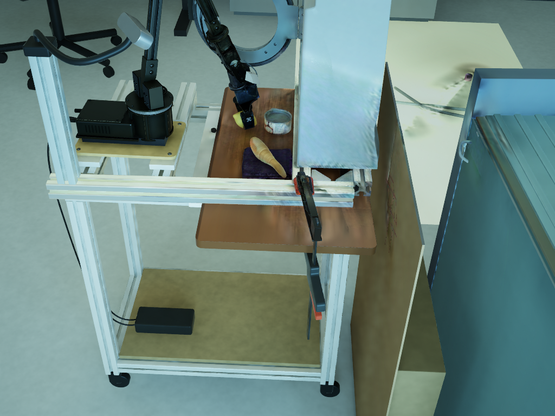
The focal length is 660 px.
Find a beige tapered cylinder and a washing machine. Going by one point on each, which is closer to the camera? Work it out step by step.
Beige tapered cylinder: at (261, 151), depth: about 141.9 cm
Washing machine: at (328, 34), depth: about 117.9 cm
Depths: 117.9 < 141.9
Closer to the camera: washing machine
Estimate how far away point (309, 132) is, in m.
1.315
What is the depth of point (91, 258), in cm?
152.8
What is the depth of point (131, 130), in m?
1.370
